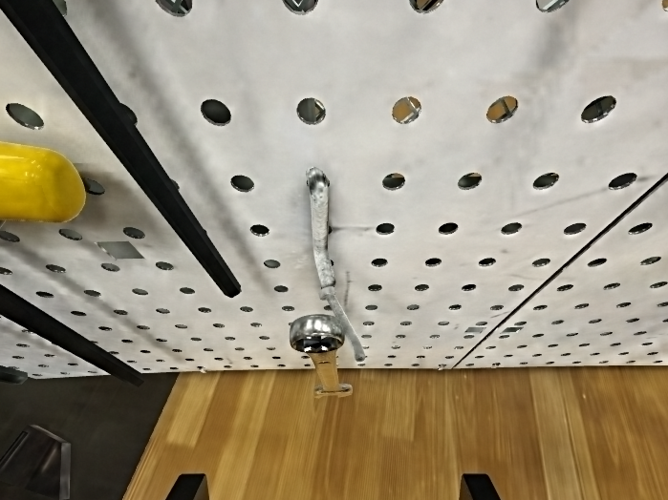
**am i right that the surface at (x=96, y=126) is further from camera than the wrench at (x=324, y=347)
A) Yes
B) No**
B

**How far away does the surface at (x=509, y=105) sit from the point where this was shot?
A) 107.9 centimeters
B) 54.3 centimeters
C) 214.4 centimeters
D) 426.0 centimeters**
B

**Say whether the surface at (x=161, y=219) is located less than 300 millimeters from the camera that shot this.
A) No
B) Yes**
B

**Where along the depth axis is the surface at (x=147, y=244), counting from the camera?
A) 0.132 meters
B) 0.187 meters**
A

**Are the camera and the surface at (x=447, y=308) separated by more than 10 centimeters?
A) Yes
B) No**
A

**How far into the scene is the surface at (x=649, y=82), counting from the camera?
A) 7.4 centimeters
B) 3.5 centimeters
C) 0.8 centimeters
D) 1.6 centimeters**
A

